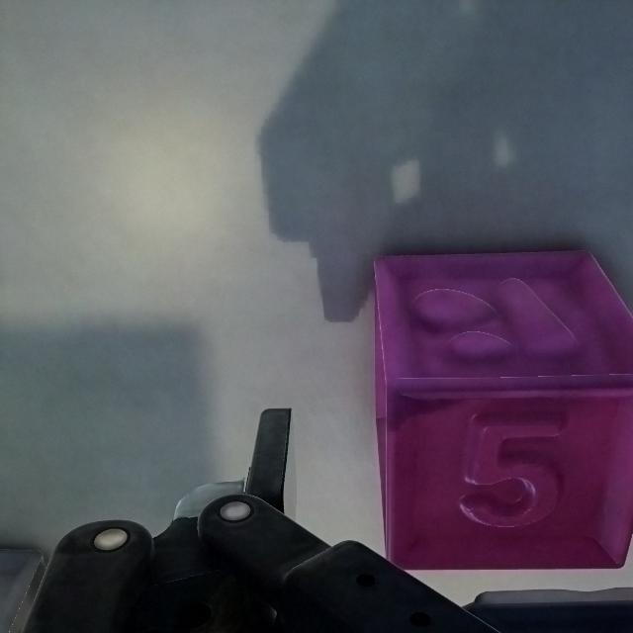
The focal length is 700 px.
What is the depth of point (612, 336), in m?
0.15
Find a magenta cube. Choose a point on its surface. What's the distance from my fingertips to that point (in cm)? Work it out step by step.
Where the fingertips would meet: at (474, 415), depth ≈ 16.9 cm
Magenta cube: at (541, 463), depth ≈ 14.6 cm
Forward = object depth − fingertip depth = 14.6 − 16.9 = -2.3 cm
Right of the fingertips ≈ 0.9 cm
Down from the fingertips ≈ 0.7 cm
Straight-line distance = √(forward² + right² + down²) = √((-2.3)² + 0.9² + 0.7²) = 2.6 cm
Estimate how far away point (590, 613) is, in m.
0.09
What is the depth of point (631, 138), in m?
0.16
